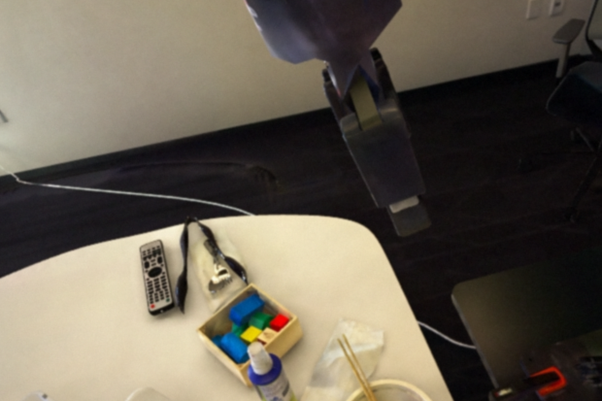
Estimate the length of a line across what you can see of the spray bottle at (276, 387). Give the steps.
Actual size ≈ 4.7 cm
Edges: (259, 396), (289, 382)
Size in the image = √((289 - 259)² + (396 - 382)²) = 33 px
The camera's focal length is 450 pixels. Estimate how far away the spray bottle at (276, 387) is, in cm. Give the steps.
Depth = focal length × actual size / size in the image = 450 × 4.7 / 33 = 64.1 cm
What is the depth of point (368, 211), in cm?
219.1
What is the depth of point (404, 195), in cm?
23.7
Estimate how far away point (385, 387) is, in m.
0.711
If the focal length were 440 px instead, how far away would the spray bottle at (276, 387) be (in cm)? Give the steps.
Depth = focal length × actual size / size in the image = 440 × 4.7 / 33 = 62.7 cm
